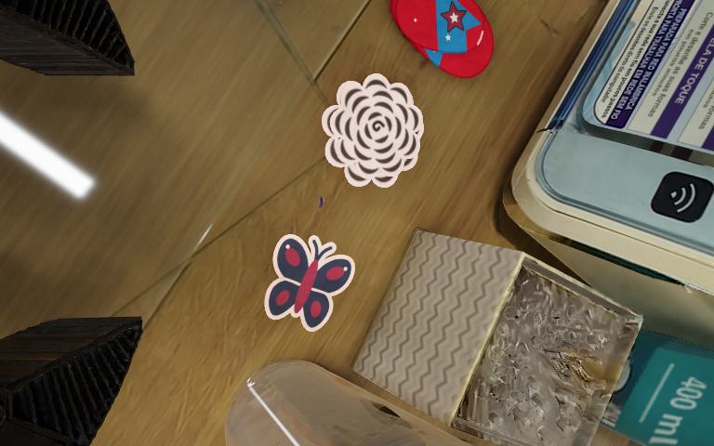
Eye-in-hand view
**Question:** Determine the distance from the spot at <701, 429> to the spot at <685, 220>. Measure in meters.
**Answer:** ~0.091 meters.

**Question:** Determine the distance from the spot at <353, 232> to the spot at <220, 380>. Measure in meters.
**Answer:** ~0.098 meters.

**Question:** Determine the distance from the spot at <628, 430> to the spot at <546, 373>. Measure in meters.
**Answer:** ~0.070 meters.

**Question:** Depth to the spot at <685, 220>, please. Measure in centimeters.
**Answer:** ~29.2 centimeters.

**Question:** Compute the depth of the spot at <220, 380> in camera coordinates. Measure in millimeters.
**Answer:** ~320 millimeters.

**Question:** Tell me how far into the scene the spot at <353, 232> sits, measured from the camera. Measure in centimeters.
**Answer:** ~34.2 centimeters.

